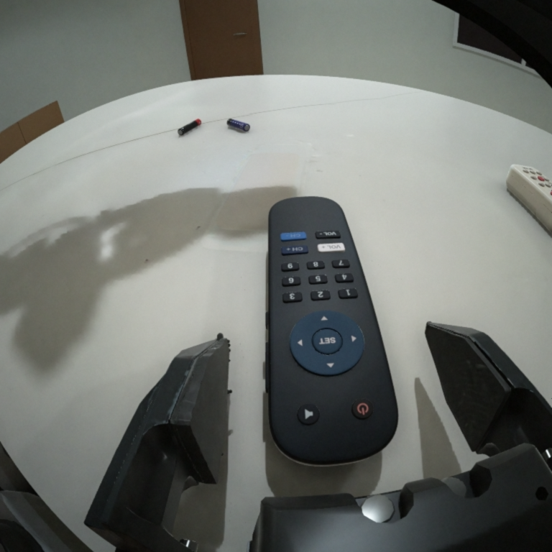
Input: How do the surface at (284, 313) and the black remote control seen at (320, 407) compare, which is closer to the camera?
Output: Of the surface at (284, 313) and the black remote control seen at (320, 407), nearest the camera position is the black remote control seen at (320, 407).
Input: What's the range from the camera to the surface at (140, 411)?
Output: The depth of the surface at (140, 411) is 6.2 centimeters.
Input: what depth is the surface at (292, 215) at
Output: The surface at (292, 215) has a depth from the camera of 15.1 centimeters.
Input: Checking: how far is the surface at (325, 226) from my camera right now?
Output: The depth of the surface at (325, 226) is 14.2 centimeters.
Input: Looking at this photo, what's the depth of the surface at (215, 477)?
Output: From the lens, the surface at (215, 477) is about 6.2 centimeters away.
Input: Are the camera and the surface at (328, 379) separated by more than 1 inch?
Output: yes
